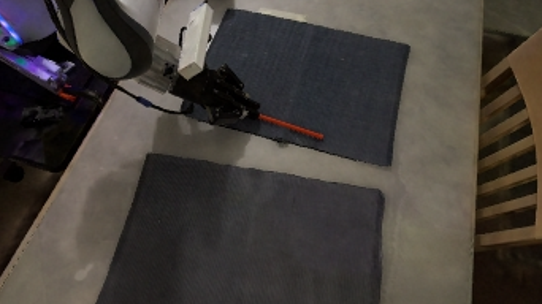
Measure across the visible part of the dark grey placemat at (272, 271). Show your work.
Actual size ≈ 44.5 cm
Opposite edges: (118, 241), (380, 293)
Size in pixels = sqrt((380 - 118)^2 + (293 - 241)^2) = 267 px
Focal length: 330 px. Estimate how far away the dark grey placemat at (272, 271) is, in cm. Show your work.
Distance = focal length * actual size / size in pixels = 330 * 44.5 / 267 = 55.0 cm
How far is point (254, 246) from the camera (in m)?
0.558
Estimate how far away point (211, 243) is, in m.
0.561
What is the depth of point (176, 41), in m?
0.755
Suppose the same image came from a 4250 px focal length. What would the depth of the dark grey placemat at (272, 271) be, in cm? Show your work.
Distance = focal length * actual size / size in pixels = 4250 * 44.5 / 267 = 708.3 cm
